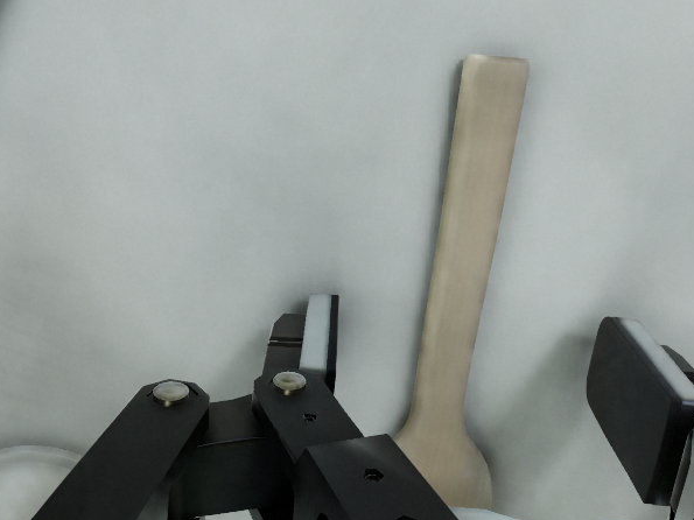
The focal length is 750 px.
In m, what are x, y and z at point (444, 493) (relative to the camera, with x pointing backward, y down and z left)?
(-0.184, 0.057, -0.024)

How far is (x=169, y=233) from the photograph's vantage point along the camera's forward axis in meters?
0.157

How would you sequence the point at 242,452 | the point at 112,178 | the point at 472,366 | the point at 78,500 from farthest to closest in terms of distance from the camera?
the point at 472,366 > the point at 112,178 > the point at 242,452 > the point at 78,500

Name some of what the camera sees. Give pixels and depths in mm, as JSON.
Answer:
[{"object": "wooden spoon", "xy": [497, 91], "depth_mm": 146}]

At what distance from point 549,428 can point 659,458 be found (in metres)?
0.050

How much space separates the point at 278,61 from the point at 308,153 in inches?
0.76

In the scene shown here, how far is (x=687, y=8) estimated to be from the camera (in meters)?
0.149

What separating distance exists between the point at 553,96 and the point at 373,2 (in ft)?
0.134

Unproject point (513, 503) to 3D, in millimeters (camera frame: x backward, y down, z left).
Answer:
(-191, 61, -42)

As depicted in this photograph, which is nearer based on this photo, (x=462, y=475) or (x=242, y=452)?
(x=242, y=452)

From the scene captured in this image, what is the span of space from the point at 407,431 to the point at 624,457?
4.8cm

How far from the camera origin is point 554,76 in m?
0.152

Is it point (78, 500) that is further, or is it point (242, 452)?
point (242, 452)

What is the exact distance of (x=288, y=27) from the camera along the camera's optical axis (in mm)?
144

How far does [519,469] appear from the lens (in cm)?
18.7

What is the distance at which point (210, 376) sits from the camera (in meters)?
0.170

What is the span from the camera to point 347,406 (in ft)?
0.577

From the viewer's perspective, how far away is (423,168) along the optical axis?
0.156m
